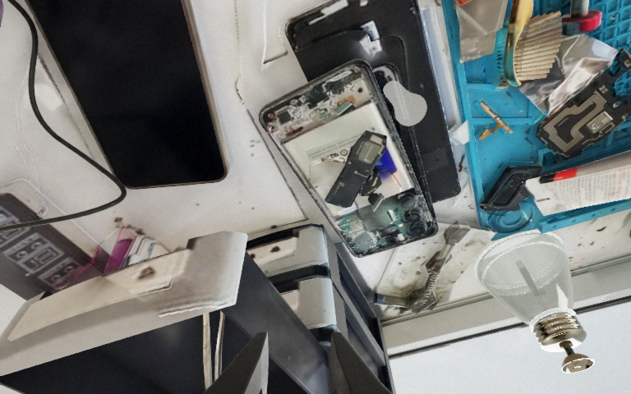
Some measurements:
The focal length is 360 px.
Which one's further back, the large glue tube near x=587, y=182 or the metal holder near x=435, y=261? Return JSON. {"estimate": "metal holder"}
Is the toothbrush near x=531, y=54 farther from the camera than the black shield near x=566, y=138, or is it the other way around? Return JSON. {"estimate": "black shield"}
Is the surface at x=81, y=5 or is the surface at x=593, y=83 the farther one from the camera? Return JSON. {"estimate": "surface at x=593, y=83"}
What's the camera depth reading for the surface at x=582, y=125, in centimetres? Return JSON. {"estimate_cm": 24.8}
Does the surface at x=570, y=330 lie beyond 50 cm of the camera? Return JSON. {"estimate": false}
Estimate the distance from the camera to the surface at x=445, y=133. [centimetres] Return JSON. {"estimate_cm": 24.8}
